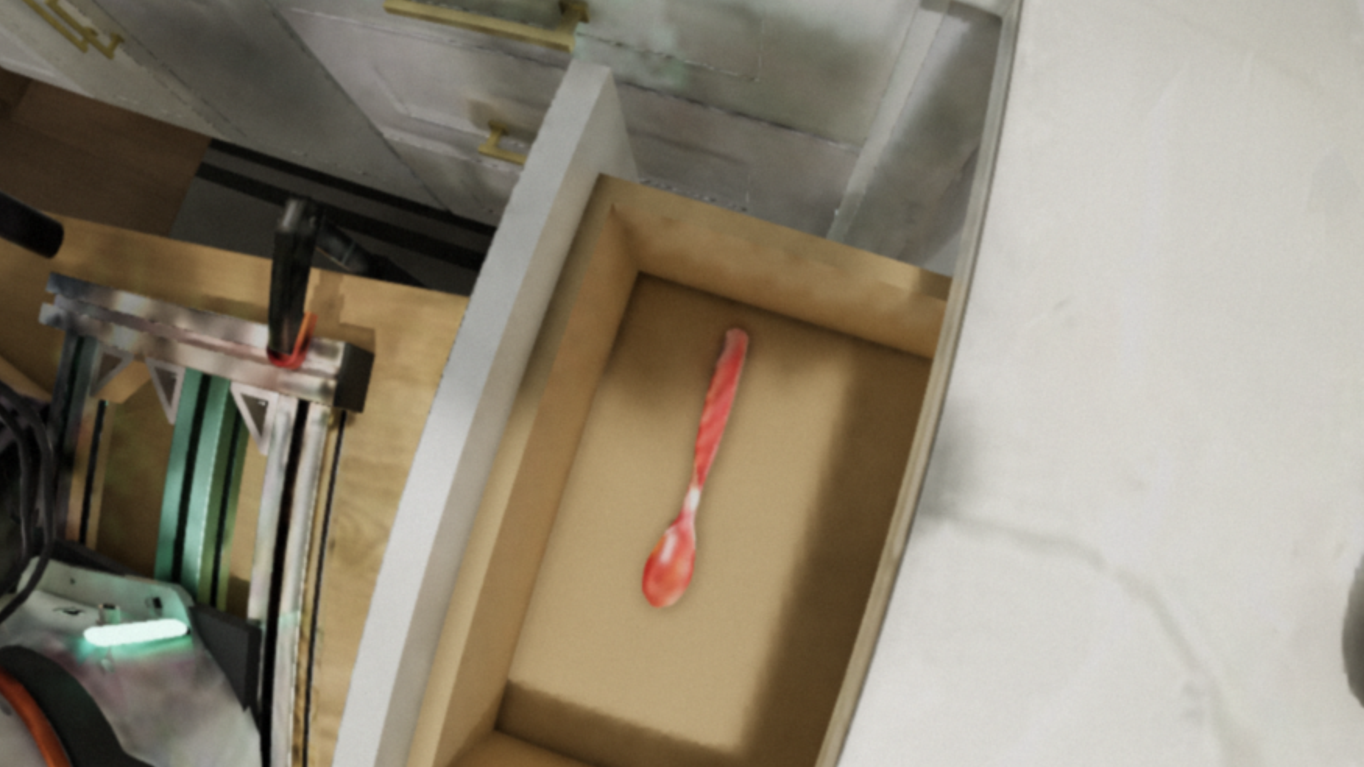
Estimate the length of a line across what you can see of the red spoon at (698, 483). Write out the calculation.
Physical span ≈ 16.3 cm
Opposite edges: (656, 606), (748, 341)
Span in pixels = sqrt((748 - 656)^2 + (606 - 341)^2) = 281 px
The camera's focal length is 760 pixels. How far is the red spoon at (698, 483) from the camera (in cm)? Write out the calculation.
Depth = focal length * physical span / span in pixels = 760 * 16.3 / 281 = 44.1 cm
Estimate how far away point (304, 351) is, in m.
0.380
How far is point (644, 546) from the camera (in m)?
0.418
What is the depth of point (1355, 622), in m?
0.227
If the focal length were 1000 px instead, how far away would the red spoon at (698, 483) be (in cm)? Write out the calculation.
Depth = focal length * physical span / span in pixels = 1000 * 16.3 / 281 = 58.0 cm
